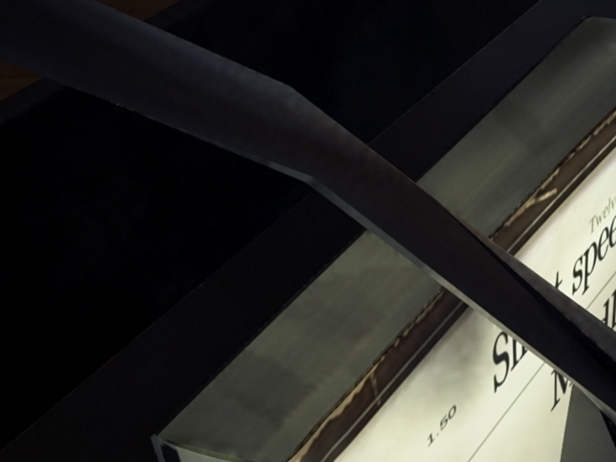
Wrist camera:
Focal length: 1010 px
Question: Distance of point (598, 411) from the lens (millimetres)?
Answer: about 106 millimetres

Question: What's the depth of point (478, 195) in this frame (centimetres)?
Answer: about 12.6 centimetres

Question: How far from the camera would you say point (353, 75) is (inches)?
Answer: about 21.2 inches

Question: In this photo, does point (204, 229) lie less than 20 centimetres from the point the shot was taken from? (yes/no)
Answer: no

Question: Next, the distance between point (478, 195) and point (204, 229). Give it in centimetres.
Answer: about 35.2 centimetres

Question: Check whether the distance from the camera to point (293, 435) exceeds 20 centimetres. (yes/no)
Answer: no

